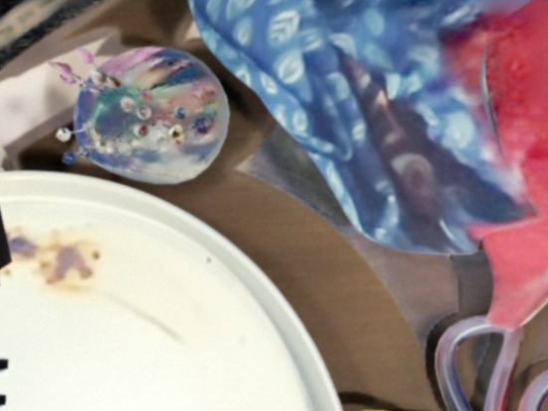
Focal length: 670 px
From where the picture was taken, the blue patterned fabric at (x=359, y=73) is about 0.282 m away.
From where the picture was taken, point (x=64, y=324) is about 0.292 m away.
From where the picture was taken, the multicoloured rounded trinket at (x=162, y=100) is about 0.302 m away.
